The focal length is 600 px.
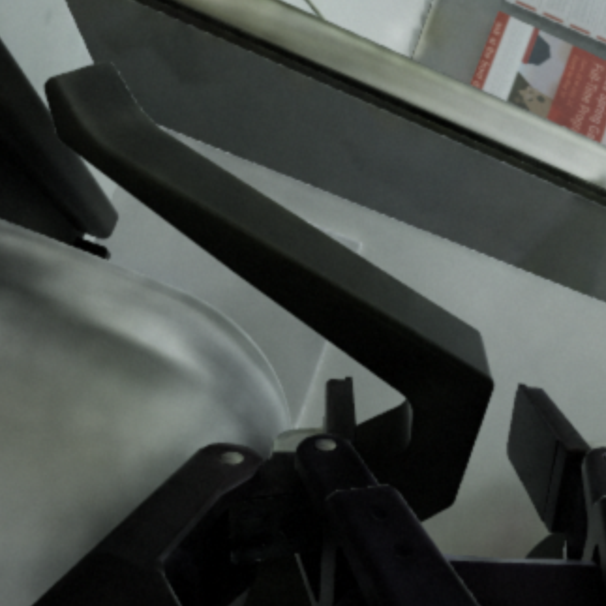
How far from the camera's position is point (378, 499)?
0.093m

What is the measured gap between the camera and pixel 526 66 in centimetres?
149.8

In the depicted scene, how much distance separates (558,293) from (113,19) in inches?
15.91

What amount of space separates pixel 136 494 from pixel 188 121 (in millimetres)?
418

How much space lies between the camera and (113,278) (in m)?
0.170

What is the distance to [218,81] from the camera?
1.660 feet

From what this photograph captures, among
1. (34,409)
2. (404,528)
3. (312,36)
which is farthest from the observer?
(312,36)

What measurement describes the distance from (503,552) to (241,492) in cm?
31.4

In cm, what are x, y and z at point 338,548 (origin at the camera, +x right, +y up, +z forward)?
(0.6, -3.9, 9.2)

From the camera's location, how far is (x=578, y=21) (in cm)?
153.2

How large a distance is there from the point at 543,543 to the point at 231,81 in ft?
1.372

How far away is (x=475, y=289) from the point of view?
388 millimetres

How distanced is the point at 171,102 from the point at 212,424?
1.342ft

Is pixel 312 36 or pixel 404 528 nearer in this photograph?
pixel 404 528

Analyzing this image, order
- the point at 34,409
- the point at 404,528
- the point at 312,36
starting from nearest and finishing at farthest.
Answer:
1. the point at 404,528
2. the point at 34,409
3. the point at 312,36

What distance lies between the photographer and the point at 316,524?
0.379 ft

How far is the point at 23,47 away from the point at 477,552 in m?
0.348

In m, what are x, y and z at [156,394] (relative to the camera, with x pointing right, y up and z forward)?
(-0.034, -0.022, 0.140)

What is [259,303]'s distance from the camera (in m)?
0.361

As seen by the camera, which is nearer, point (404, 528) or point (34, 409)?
point (404, 528)

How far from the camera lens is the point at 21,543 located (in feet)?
0.383

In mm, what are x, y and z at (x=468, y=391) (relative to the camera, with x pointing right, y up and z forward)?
(38, -21, 135)
